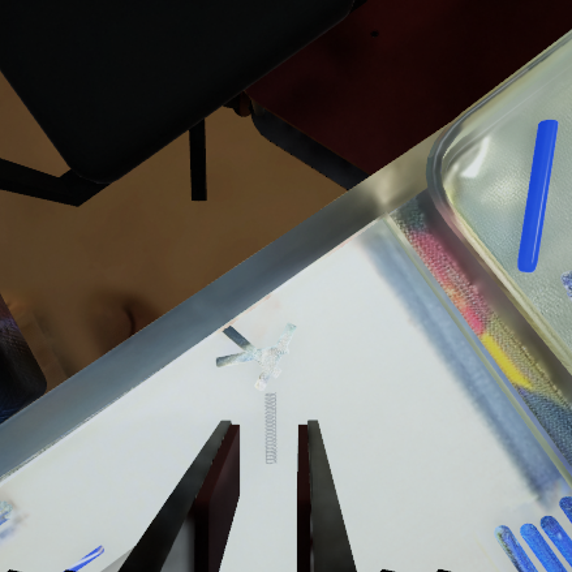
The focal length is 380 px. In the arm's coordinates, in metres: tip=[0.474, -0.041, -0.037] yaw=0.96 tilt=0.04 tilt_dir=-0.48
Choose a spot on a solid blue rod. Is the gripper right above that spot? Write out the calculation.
Solid blue rod: at (530, 237)
Where the gripper would land: (273, 427)
Gap right in the image ≈ 0.094 m
Gap up in the image ≈ 0.072 m
Image right, in the arm's axes = (cos(yaw), sin(yaw)) = (cos(0.96), sin(0.96)) = (0.574, 0.819)
Image up, in the arm's axes = (-sin(yaw), cos(yaw)) = (-0.819, 0.574)
Move = gap right × image right + gap up × image up = 0.094 × (0.574, 0.819) + 0.072 × (-0.819, 0.574) = (-0.005, 0.118) m
Target = tip + move = (0.474, -0.041) + (-0.005, 0.118) = (0.469, 0.077) m
Length of the move = √((-0.005)² + 0.118²) = 0.118 m
Lined up (within 0.02 m)? 0.118 ≥ 0.02, so no
